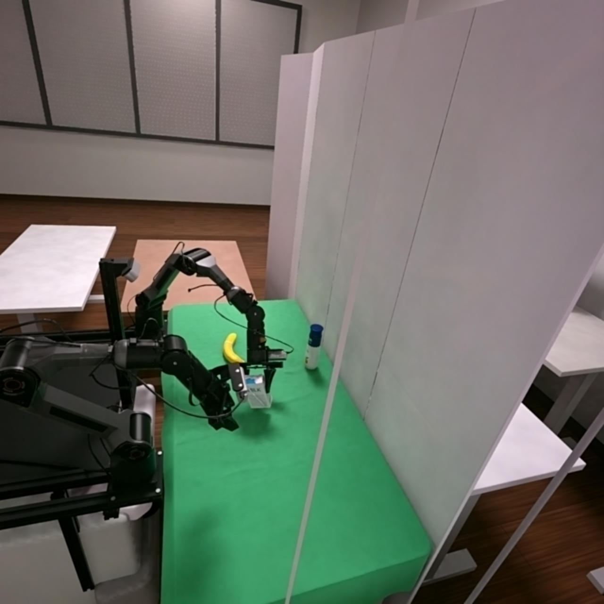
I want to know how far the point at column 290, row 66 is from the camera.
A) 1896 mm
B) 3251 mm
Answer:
A
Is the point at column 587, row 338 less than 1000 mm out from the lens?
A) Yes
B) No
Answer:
B
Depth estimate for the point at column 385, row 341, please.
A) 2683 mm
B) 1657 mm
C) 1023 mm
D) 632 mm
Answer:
C
